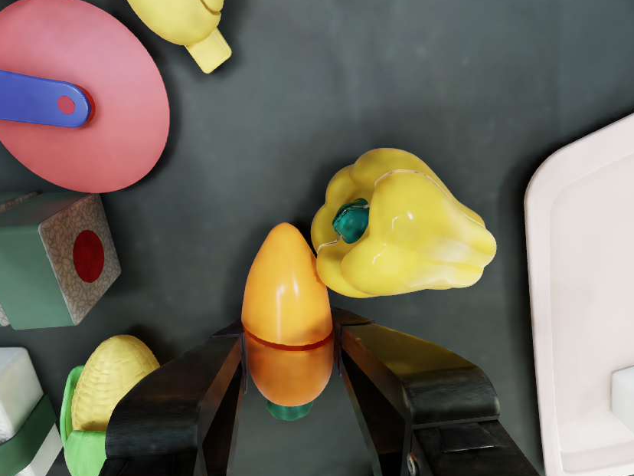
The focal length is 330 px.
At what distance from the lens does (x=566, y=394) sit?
0.196 metres

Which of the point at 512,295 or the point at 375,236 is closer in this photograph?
the point at 375,236

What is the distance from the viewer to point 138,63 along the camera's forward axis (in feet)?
0.331

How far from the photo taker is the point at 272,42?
11.1cm

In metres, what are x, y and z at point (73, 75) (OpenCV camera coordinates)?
(-0.078, -0.052, 0.099)

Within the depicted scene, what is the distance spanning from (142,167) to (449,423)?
11.9cm

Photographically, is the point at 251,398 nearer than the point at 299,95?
No

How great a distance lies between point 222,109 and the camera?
117 millimetres

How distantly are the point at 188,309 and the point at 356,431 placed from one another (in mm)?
121

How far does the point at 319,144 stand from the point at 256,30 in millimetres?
43

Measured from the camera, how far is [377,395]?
0.116m

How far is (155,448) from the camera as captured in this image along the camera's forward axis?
0.066 metres

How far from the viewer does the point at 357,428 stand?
7.54 inches

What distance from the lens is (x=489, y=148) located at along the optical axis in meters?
0.136

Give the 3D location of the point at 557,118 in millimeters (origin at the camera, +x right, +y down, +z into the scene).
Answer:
(90, -45, 135)

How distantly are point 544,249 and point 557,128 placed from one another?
0.154ft

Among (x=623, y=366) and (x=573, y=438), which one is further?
(x=573, y=438)
